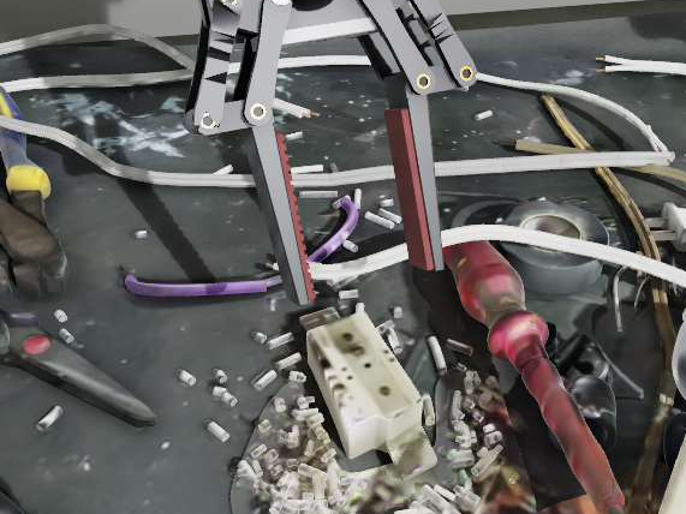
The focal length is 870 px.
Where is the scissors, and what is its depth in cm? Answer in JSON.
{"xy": [75, 376], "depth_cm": 41.2}
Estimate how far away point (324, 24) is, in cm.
34.4
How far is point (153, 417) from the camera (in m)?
0.39
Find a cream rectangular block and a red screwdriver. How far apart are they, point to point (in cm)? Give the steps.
Cream rectangular block: at (356, 377), depth ≈ 39.7 cm
Red screwdriver: at (511, 324), depth ≈ 40.2 cm
Difference in the image plane ≈ 7.5 cm
Depth difference = 40.2 - 39.7 = 0.5 cm
Total distance = √(difference in the image plane² + depth difference²) = √(7.5² + 0.5²) = 7.5 cm
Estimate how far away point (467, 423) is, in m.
0.40
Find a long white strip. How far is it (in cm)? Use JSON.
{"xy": [583, 160], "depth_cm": 54.7}
